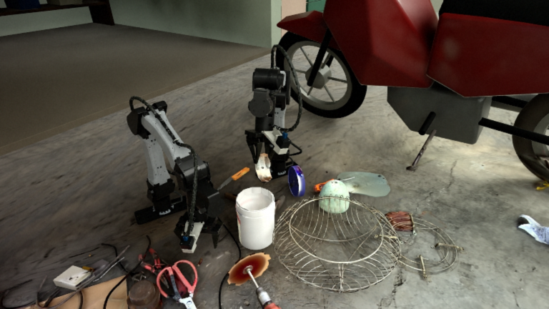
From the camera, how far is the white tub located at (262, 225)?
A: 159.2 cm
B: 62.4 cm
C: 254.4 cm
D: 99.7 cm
D

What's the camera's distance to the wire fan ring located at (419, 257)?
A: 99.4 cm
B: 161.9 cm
A

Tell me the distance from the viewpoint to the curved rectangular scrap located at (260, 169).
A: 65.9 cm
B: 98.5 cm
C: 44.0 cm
B

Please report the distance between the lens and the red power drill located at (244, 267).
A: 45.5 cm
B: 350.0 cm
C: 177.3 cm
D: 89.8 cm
D

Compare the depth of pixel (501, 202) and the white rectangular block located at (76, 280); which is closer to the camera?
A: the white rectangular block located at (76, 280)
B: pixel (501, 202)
A

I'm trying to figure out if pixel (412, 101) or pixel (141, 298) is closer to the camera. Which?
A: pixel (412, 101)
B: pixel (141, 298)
B

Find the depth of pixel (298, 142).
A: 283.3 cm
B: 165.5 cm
B

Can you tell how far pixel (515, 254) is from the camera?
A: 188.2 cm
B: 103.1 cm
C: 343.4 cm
B

